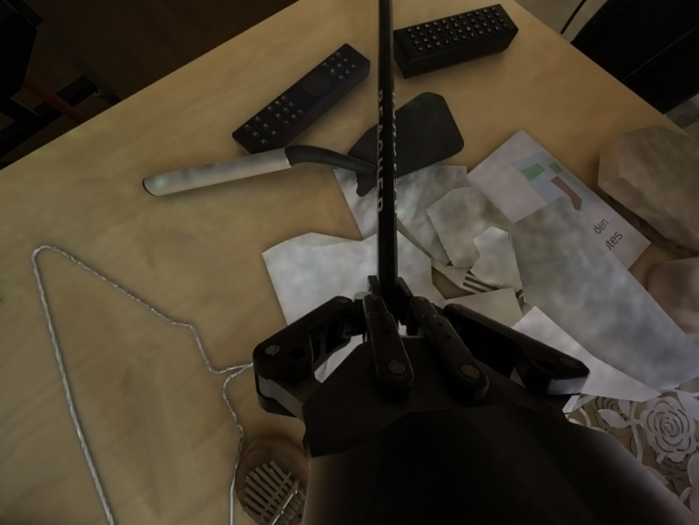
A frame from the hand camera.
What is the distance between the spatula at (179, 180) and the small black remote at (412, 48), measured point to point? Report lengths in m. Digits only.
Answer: 0.321
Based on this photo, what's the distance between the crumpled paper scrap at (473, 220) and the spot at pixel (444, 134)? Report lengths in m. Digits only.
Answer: 0.097
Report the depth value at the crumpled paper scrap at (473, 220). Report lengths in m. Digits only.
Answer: 0.214
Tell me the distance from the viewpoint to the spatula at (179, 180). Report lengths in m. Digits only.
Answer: 0.224
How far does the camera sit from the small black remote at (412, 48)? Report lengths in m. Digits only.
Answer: 0.264
